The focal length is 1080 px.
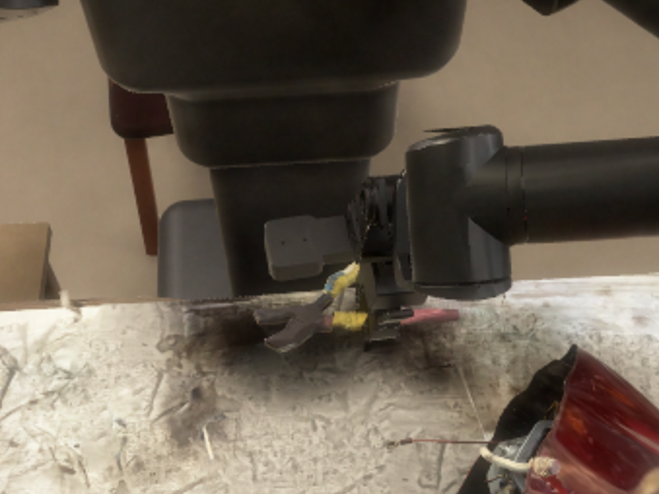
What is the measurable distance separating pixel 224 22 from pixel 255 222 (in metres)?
0.366

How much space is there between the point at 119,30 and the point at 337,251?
0.261 m

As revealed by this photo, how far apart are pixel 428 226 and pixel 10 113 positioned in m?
1.677

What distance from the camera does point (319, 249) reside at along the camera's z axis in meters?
0.941

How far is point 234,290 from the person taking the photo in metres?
1.381

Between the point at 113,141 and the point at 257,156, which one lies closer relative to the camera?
the point at 257,156

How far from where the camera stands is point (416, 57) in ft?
3.166

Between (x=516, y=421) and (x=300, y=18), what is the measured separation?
449 millimetres

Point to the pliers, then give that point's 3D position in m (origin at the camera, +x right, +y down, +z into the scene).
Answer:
(292, 337), at (-0.038, 0.092, 1.107)

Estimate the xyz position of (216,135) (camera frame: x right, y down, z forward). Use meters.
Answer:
(-0.112, -0.111, 1.085)

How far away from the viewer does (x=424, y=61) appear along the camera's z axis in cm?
97.1

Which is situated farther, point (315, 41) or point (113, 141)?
point (113, 141)

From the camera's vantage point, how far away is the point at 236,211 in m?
1.215

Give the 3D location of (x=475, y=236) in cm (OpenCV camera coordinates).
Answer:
(10.8, -0.8, 79.9)

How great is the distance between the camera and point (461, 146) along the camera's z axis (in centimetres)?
79.3

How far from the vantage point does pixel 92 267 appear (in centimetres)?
207.4

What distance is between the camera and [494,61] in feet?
7.683
